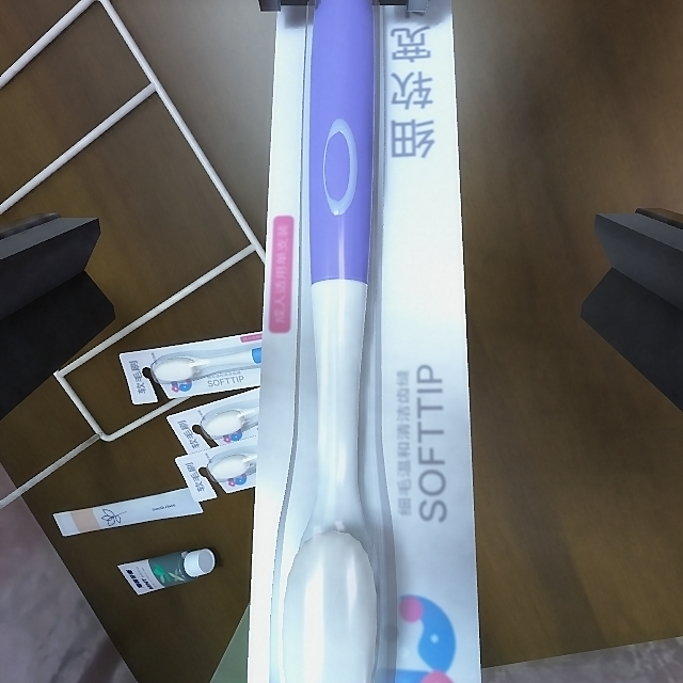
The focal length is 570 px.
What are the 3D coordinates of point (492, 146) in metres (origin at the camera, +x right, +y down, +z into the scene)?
(0.091, -0.117, 0.344)

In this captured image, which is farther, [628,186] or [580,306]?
[580,306]

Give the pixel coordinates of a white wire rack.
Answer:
(56, 163)

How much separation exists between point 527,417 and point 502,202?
14.8 cm

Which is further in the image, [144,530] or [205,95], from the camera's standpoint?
[144,530]

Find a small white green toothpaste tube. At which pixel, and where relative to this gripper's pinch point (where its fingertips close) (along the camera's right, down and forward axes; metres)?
[154, 572], offset (-0.162, 0.220, 0.366)

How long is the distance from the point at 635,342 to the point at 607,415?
12.77 inches

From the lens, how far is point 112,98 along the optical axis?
1.252 feet

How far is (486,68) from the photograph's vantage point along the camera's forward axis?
33.1 cm

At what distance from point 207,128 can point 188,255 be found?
8.7 centimetres

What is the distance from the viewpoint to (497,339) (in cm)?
38.2

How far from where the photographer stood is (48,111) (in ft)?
1.291

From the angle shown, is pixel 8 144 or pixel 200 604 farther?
pixel 200 604

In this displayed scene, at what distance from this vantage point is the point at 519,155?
1.124 ft

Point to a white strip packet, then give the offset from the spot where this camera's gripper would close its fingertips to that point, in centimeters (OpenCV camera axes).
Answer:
(172, 507), offset (-14.3, 16.0, 35.2)

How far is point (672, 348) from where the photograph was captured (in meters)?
0.083

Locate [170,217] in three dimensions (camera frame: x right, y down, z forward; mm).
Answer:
(-120, -87, 400)

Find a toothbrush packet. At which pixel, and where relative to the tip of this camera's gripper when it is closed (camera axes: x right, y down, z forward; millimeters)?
[236, 425], offset (-78, 83, 295)

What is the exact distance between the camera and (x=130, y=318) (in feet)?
1.422

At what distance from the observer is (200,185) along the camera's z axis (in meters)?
0.389

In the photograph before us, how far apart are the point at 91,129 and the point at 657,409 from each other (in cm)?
42.3
